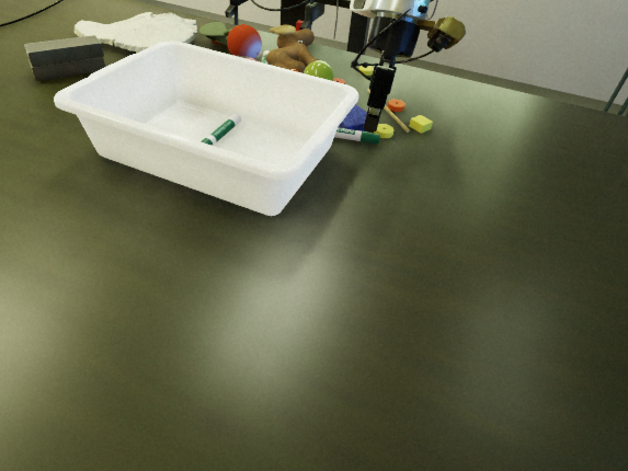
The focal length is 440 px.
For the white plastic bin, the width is 362 millimeters.
